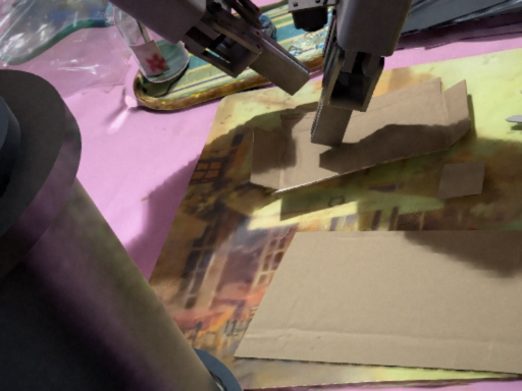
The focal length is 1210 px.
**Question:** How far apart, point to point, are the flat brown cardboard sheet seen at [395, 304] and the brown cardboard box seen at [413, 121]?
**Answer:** 0.18 metres.

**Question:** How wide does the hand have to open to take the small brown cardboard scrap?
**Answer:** 0.03 metres.

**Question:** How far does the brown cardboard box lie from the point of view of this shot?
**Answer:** 0.93 metres.

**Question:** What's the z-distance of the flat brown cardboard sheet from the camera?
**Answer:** 0.81 metres.

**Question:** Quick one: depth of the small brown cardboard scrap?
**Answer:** 0.87 metres.

